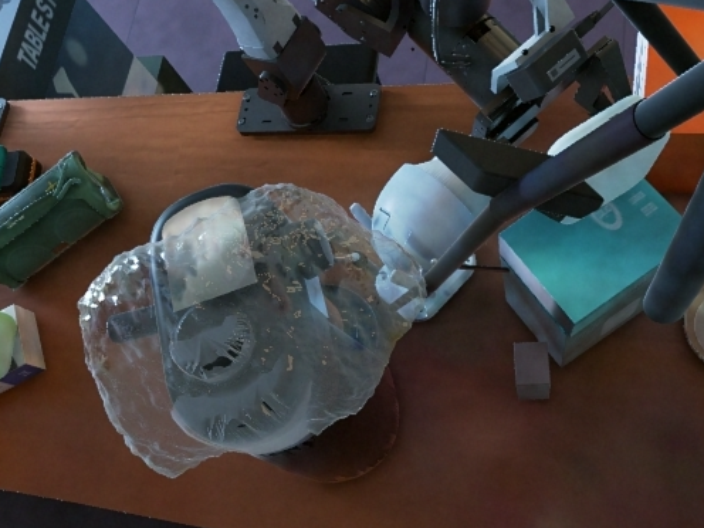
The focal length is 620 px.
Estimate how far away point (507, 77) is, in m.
0.440
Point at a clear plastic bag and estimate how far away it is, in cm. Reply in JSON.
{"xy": [190, 286], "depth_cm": 44.1}
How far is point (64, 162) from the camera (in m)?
0.811
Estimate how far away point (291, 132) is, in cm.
83.9
